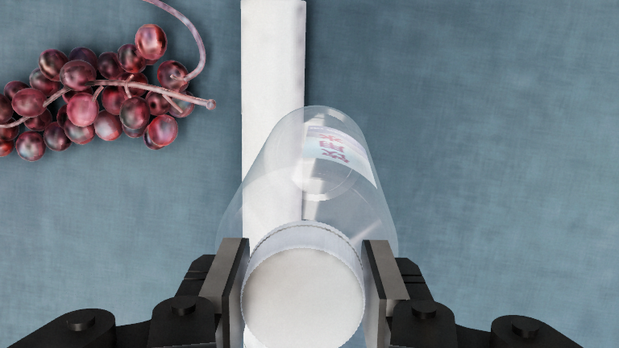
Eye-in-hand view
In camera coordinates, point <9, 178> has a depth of 384 mm.
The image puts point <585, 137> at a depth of 375 mm.
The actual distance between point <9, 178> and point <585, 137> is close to 391 mm.
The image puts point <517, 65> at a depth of 362 mm.
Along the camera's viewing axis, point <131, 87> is 346 mm out.
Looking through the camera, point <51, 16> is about 355 mm away.
